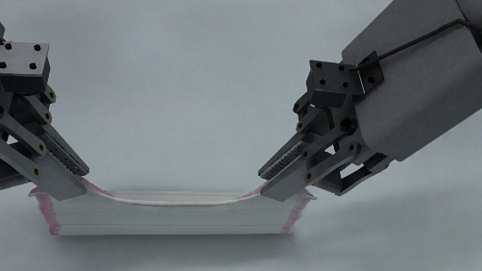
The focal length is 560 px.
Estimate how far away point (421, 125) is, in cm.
35.1
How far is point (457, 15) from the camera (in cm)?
33.1
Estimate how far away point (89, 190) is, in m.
0.44
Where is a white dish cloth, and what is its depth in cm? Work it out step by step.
Pixel: (123, 213)
Edges: (38, 204), (307, 204)
Size in pixels = 307 - 38 = 269 px
Real size ≈ 22.4 cm
Distance from the camera = focal length × real size / size in pixels = 560 × 22.4 / 269 = 46.6 cm
